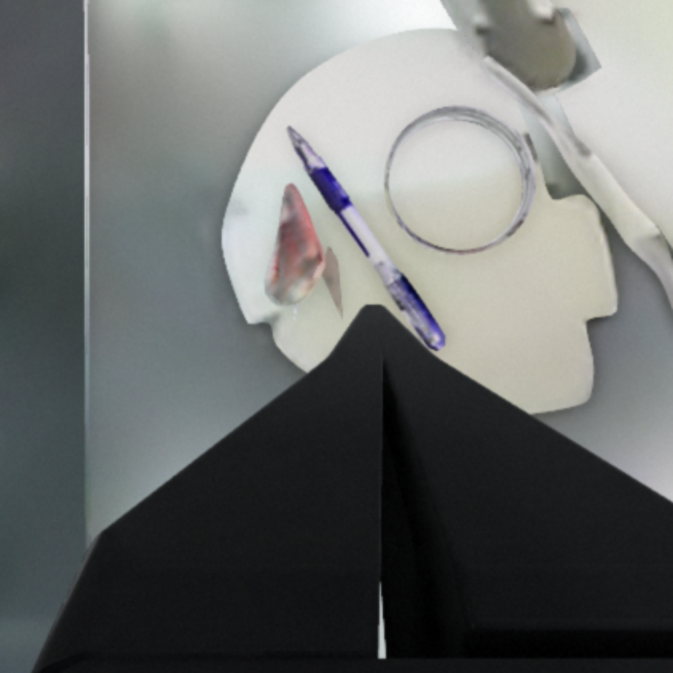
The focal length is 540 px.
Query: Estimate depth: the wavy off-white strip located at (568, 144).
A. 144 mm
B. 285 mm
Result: B
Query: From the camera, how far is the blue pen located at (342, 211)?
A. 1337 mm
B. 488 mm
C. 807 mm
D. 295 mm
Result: D
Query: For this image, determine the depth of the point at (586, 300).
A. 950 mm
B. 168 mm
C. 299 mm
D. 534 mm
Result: C
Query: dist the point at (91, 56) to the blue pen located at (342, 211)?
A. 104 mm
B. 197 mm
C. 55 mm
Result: B
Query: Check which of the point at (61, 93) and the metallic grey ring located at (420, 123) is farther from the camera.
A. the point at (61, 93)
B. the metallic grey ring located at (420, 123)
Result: A
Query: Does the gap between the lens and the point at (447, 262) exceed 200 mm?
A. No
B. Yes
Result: B
